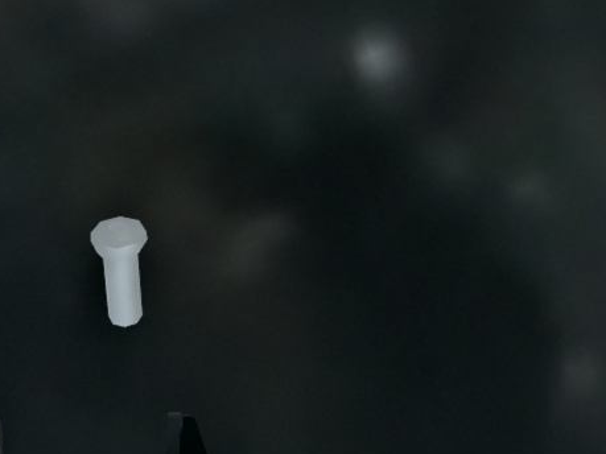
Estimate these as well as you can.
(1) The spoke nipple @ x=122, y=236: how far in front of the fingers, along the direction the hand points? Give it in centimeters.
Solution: about 2.0 cm
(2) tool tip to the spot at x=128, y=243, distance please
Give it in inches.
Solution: about 0.8 in
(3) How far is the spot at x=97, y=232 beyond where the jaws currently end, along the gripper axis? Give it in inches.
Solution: about 0.8 in
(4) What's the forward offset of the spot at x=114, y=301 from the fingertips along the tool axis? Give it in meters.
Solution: about 0.020 m
